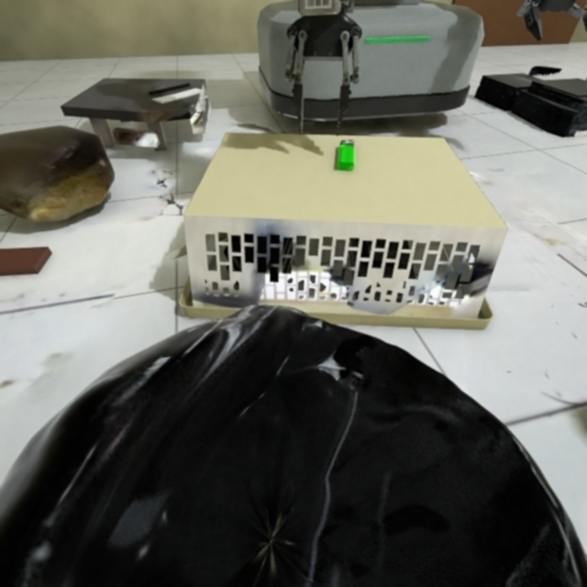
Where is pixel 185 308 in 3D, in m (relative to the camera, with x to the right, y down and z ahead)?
(-0.141, 0.020, 0.438)

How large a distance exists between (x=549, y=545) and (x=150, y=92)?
1078 millimetres

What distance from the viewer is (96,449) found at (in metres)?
0.146

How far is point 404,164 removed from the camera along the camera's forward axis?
0.473 metres

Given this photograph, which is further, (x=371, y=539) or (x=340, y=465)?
(x=340, y=465)

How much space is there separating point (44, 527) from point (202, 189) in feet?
1.186

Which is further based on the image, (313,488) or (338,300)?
(338,300)

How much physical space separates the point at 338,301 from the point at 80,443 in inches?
13.09

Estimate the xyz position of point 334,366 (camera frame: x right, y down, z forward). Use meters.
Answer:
(0.034, 0.060, 0.277)

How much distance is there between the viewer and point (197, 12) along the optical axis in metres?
1.758

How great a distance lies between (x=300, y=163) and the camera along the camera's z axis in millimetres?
472

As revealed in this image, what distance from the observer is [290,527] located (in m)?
0.216

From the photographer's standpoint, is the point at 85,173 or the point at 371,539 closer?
the point at 371,539

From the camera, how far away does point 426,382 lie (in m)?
0.249

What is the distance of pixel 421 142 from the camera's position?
21.04 inches

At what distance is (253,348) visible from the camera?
0.235m

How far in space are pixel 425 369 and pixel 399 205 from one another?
0.698ft
